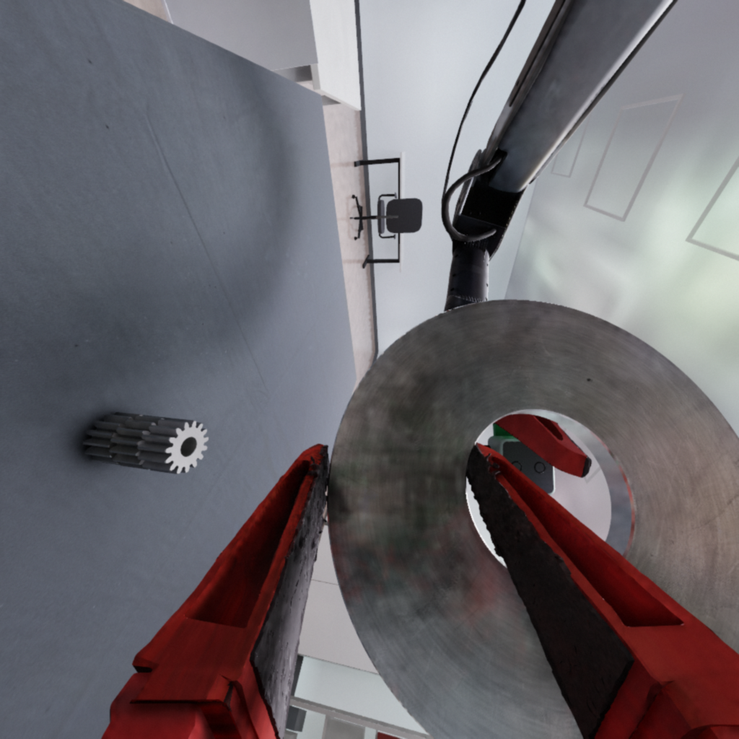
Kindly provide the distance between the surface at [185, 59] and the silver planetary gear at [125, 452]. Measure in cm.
39.5 centimetres

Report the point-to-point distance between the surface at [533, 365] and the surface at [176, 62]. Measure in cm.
~43.7 centimetres

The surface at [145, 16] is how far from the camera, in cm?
Depth: 23.8 centimetres.

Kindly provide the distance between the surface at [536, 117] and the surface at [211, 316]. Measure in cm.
It comes to 44.2 centimetres.

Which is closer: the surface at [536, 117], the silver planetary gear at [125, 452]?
The silver planetary gear at [125, 452] is closer.

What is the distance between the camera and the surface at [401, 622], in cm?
It's 7.2 centimetres away.

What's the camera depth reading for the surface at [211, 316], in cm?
Looks like 33.4 centimetres.

